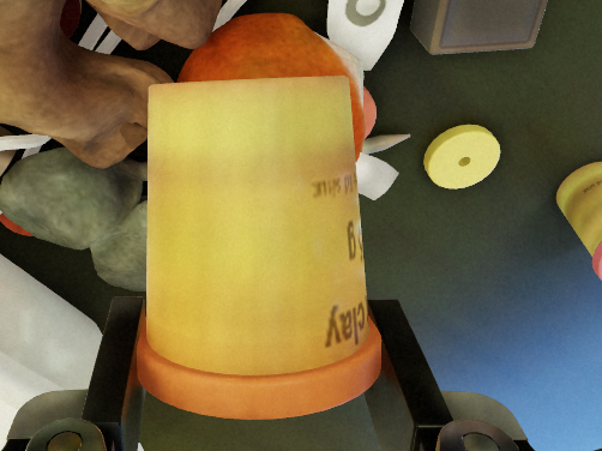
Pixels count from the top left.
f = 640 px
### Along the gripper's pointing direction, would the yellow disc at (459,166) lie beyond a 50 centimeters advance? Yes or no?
no

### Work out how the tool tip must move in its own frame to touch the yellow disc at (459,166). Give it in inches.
right 4.9 inches, down 1.7 inches and forward 7.9 inches

